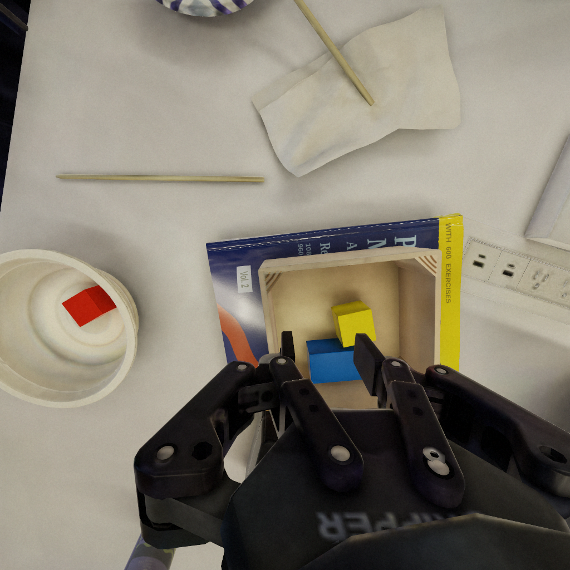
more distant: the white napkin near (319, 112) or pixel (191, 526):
white napkin near (319, 112)
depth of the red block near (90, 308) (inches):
9.8
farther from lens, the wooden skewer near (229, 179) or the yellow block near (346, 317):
wooden skewer
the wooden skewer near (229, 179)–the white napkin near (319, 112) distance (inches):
4.3
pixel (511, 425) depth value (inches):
3.4
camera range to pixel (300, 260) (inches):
7.8
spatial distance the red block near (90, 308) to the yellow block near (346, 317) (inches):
9.8
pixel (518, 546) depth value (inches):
1.2
